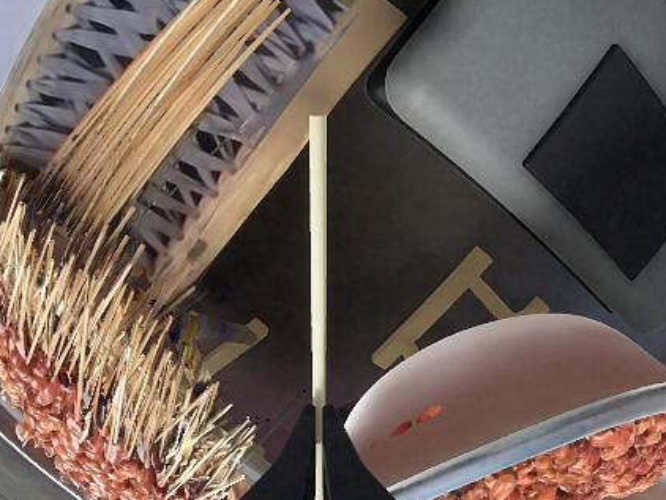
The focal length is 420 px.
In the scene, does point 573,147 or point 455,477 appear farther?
point 573,147

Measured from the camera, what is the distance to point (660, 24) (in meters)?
0.27

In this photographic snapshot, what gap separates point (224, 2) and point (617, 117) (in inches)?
13.48

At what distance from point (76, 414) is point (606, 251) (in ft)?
1.68

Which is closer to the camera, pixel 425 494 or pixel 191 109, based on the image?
pixel 425 494

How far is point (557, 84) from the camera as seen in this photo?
303 millimetres

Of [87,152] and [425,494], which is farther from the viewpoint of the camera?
[87,152]

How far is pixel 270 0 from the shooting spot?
0.829ft

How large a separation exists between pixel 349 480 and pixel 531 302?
618 millimetres

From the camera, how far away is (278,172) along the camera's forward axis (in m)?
0.29

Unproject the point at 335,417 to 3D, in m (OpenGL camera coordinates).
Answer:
(0.001, -0.045, -0.105)

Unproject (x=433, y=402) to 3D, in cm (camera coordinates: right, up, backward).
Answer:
(7.1, -10.8, -27.7)

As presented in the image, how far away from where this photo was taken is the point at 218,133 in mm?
288

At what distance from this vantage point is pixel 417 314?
1.999 ft

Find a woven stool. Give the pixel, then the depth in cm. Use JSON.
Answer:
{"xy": [306, 44], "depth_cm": 25.7}

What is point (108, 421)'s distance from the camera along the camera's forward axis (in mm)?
305

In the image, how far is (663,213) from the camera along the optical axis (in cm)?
33.7

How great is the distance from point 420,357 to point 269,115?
231mm
